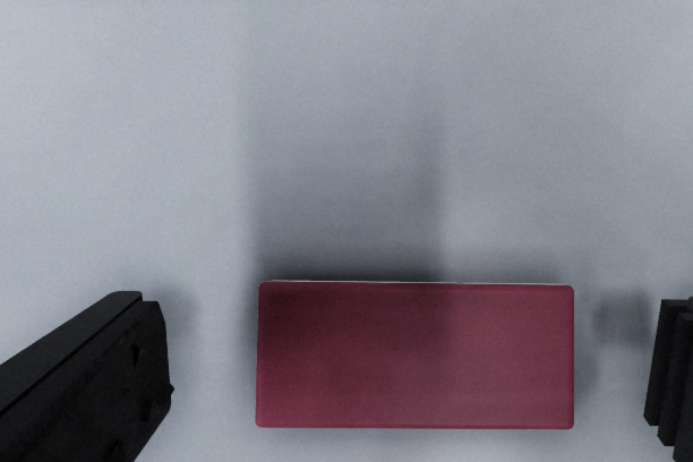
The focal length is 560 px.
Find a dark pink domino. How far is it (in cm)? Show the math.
Position in the image: (315, 348)
Endpoints: (257, 353), (574, 357)
Size in pixels = sqrt((574 - 257)**2 + (357 - 353)**2) = 317 px
Actual size ~ 4.2 cm
Distance from the camera = focal length * actual size / size in pixels = 560 * 4.2 / 317 = 7.4 cm
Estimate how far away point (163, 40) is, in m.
0.083
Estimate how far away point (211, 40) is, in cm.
8.3
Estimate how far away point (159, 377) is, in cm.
6.5
